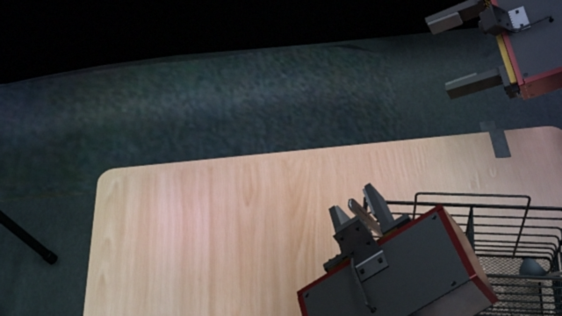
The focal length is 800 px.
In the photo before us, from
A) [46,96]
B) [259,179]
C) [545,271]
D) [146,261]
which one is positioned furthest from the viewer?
[46,96]

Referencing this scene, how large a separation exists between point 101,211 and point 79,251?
78.2 cm

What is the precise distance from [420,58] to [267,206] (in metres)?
1.143

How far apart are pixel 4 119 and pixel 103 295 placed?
3.975 ft

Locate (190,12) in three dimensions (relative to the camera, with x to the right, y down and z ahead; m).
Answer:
(-0.200, -0.324, 1.791)

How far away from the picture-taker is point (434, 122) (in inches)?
74.22

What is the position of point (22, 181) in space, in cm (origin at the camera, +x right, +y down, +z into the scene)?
(-60.4, 5.4, 187.6)

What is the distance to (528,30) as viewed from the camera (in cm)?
87.5

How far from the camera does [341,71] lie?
2.014 m

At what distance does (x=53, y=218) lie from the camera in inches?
70.94

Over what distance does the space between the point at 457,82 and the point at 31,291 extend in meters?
1.128

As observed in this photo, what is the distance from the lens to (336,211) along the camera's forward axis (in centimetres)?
74.9

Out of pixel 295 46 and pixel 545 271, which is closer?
pixel 545 271

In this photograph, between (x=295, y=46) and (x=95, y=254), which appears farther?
(x=295, y=46)

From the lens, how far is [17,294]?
66.33 inches

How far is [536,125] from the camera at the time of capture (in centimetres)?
185.5

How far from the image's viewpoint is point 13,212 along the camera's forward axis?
5.972 feet

